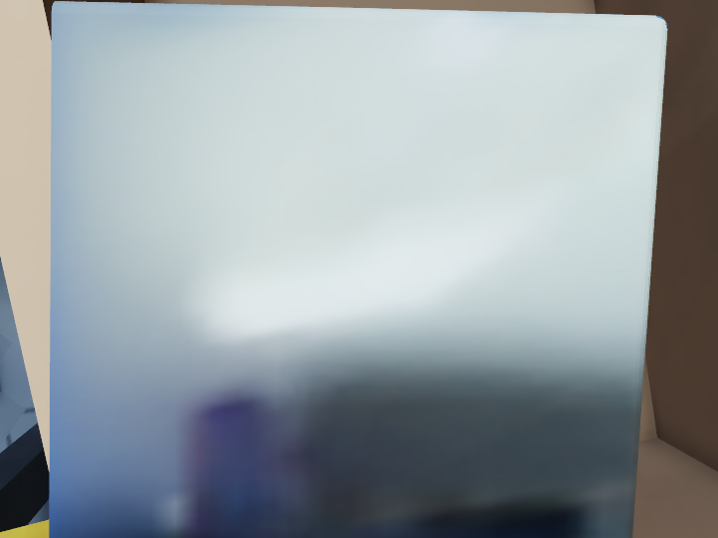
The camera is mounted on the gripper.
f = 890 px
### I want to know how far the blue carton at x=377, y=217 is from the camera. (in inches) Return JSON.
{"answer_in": 2.7}

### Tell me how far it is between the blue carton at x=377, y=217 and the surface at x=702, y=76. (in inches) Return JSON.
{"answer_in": 10.6}

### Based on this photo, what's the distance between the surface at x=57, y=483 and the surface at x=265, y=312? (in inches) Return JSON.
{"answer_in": 0.9}

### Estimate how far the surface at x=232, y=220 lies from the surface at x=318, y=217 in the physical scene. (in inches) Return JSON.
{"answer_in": 0.3}

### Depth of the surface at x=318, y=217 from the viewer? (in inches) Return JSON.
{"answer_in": 2.7}

